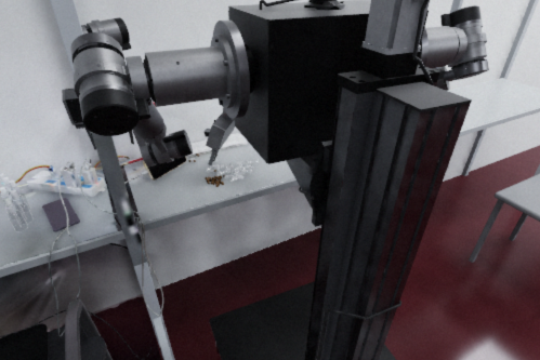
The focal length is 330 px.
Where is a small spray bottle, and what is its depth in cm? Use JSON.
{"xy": [17, 218], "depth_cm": 90.0}
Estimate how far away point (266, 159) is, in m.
0.58
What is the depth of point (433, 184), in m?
0.47
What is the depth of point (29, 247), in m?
0.87
